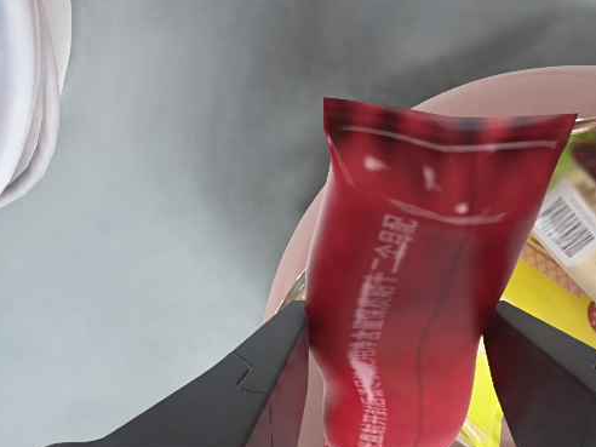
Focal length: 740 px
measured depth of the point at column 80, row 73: 10.4 inches
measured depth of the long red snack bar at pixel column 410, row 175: 4.6 inches
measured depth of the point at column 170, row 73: 10.4 inches
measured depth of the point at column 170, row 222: 12.0 inches
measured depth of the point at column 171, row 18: 9.9 inches
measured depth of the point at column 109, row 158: 11.3 inches
